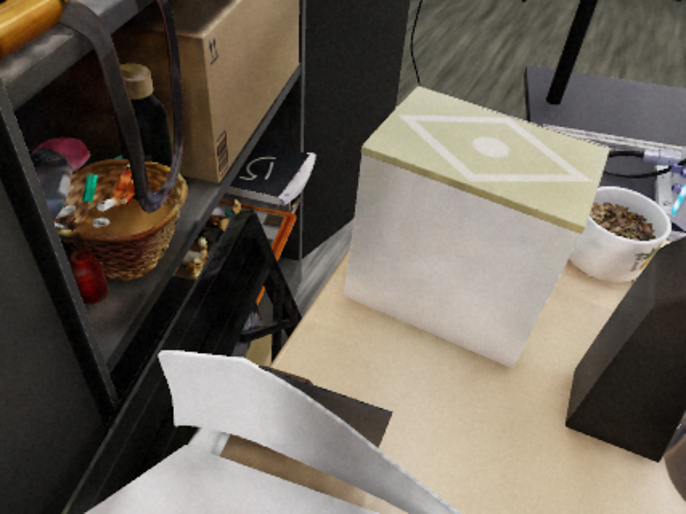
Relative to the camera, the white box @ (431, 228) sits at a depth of 439 millimeters.
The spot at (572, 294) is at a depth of 554 millimeters.
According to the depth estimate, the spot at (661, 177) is 1029 millimeters from the camera.
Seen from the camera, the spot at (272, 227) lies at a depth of 1353 millimeters.
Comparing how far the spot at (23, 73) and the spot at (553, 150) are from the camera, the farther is the spot at (23, 73).
